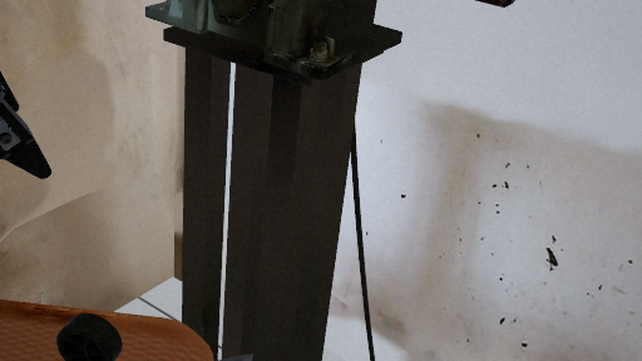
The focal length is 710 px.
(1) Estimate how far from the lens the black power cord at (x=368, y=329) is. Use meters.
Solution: 0.930 m
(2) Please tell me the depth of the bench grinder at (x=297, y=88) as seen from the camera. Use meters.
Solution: 0.585 m
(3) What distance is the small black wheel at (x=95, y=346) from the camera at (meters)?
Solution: 0.475 m
